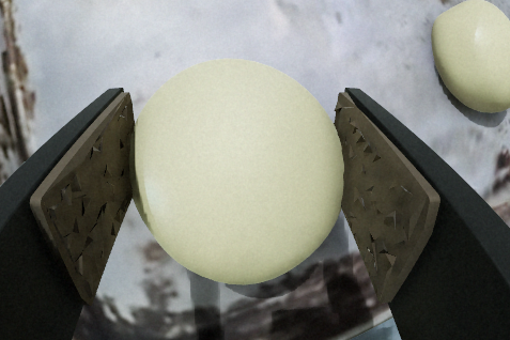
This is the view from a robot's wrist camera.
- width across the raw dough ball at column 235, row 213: 5.2 cm.
